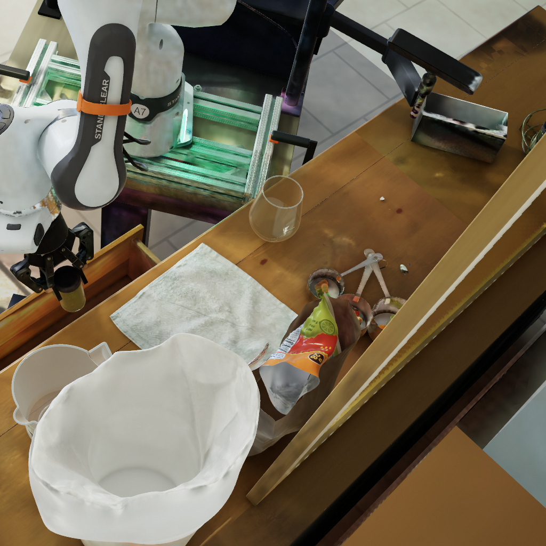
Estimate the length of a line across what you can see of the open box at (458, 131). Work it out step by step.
Actual size ≈ 10.2 cm
Edges: (453, 152), (467, 101)
Size in pixels = √((467 - 453)² + (152 - 101)²) = 53 px
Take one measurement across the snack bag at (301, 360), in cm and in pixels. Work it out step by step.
Actual size ≈ 12.7 cm
Edges: (269, 398), (335, 322)
Size in pixels = √((335 - 269)² + (398 - 322)²) = 101 px
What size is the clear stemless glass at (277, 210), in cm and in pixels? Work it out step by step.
Actual size ≈ 11.5 cm
Edges: (263, 239), (293, 179)
Size in pixels = √((293 - 263)² + (239 - 179)²) = 67 px
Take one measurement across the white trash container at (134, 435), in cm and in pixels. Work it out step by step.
Actual size ≈ 23.0 cm
Edges: (37, 424), (249, 450)
Size in pixels = √((249 - 37)² + (450 - 424)²) = 214 px
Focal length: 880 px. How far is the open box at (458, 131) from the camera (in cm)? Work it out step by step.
Depth = focal length × actual size / size in pixels = 880 × 10.2 / 53 = 169.4 cm
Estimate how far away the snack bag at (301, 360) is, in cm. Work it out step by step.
Depth = focal length × actual size / size in pixels = 880 × 12.7 / 101 = 110.7 cm
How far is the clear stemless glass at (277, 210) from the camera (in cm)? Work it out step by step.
Depth = focal length × actual size / size in pixels = 880 × 11.5 / 67 = 151.0 cm
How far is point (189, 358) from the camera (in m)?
1.038
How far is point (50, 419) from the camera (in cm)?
95.3
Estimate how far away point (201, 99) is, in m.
1.775
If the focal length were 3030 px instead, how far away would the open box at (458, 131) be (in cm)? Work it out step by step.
Depth = focal length × actual size / size in pixels = 3030 × 10.2 / 53 = 583.1 cm
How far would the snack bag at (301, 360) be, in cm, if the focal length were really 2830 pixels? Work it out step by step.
Depth = focal length × actual size / size in pixels = 2830 × 12.7 / 101 = 355.9 cm
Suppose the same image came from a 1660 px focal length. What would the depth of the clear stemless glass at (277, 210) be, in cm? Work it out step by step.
Depth = focal length × actual size / size in pixels = 1660 × 11.5 / 67 = 284.9 cm
